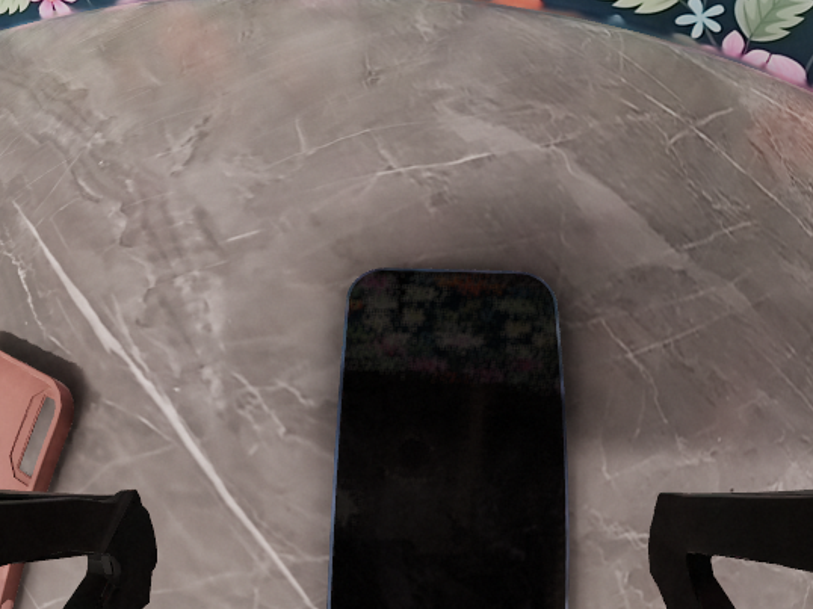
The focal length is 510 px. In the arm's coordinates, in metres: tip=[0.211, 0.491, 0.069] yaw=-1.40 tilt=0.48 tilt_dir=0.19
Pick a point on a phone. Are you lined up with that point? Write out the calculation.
Phone: pixel (485, 525)
Going straight down, the gripper lands at: (403, 544)
Offset right in the image ≈ 0.024 m
Offset up in the image ≈ 0.005 m
Image right, in the arm's axes = (cos(yaw), sin(yaw)) = (cos(-1.40), sin(-1.40)) = (0.170, -0.985)
Image up, in the arm's axes = (-sin(yaw), cos(yaw)) = (0.985, 0.170)
Move = offset right · image right + offset up · image up = 0.024 · (0.170, -0.985) + 0.005 · (0.985, 0.170) = (0.009, -0.023) m
New position = tip + move = (0.211, 0.491) + (0.009, -0.023) = (0.220, 0.468) m
Length of the move = √(0.009² + (-0.023)²) = 0.025 m
Lined up (within 0.02 m)? 0.025 ≥ 0.02, so no
